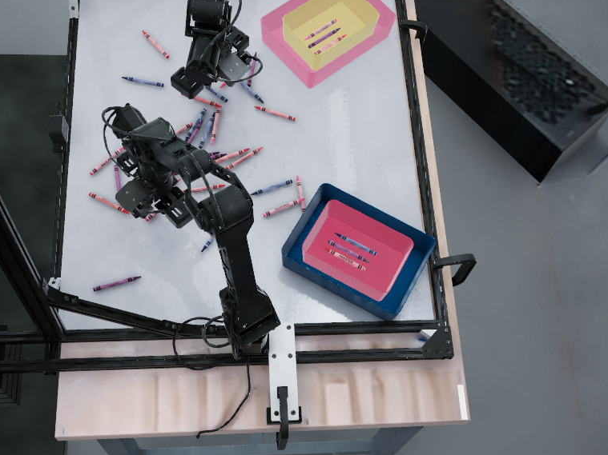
the yellow box at column 360, row 13 observed depth (feet): 6.3
d(the yellow box at column 360, row 13, the pink box at column 389, row 257) (feet): 2.0
the pink box at column 389, row 257 to the spot at column 235, row 313 depth separation (feet): 0.8
the spot at column 245, row 157 or the spot at column 53, row 187 nearer camera: spot at column 245, row 157
depth reading for the spot at column 379, row 63 (feet): 6.2
the spot at column 449, row 76 observed depth (feet): 8.9
how much farther the spot at column 577, row 257 is than the spot at column 92, row 72 (feet): 2.5
